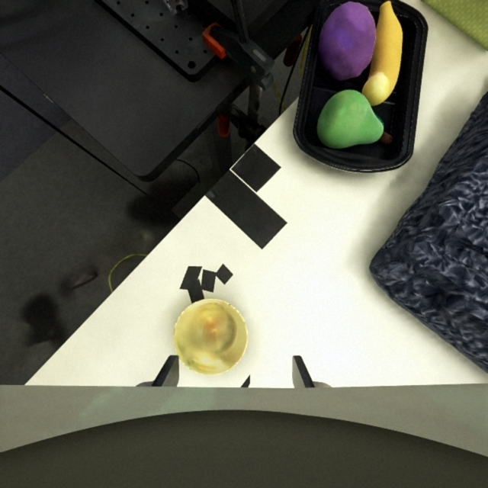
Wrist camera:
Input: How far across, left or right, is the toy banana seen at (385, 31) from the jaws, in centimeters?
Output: 18.9 cm right.
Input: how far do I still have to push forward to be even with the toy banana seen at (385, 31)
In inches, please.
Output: 5.1 in.
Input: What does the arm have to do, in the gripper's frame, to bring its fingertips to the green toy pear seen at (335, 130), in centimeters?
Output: 11.3 cm right, 22.0 cm up, 9.2 cm forward.
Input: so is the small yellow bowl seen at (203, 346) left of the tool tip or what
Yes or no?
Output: Yes.
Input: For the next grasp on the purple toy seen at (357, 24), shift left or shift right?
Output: Right.
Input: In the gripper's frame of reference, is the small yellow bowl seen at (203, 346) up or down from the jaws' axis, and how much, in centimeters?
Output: 3.9 cm down.
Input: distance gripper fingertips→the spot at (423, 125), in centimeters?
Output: 39.2 cm.
